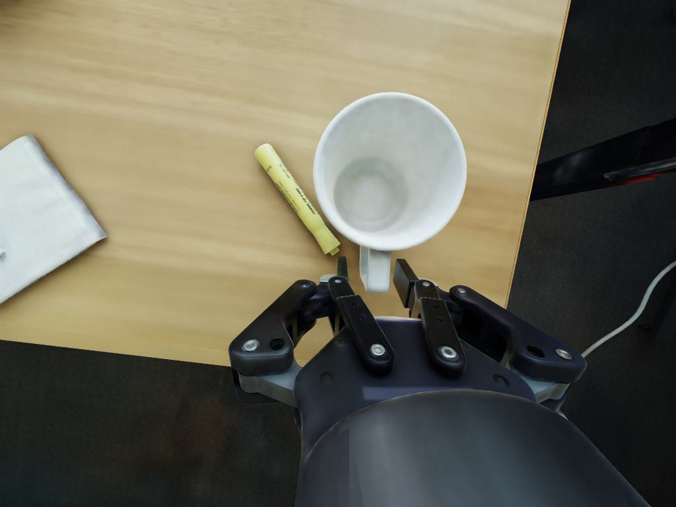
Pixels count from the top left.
left or right for the yellow marker at (310, 218)
Return JSON.
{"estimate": "left"}
To aim at the white cup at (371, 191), where should the TCP go, across and up or down? In cm, please. Return JSON. Positive means right and down.
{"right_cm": 0.8, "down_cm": -5.3}
What about the point at (21, 203), within 71 centimetres of the jaw tips? Return JSON.
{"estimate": true}
For the point at (251, 75), what's the left/right correction for the gripper? In cm, please. Return JSON. Count right as positive.
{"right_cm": -10.9}
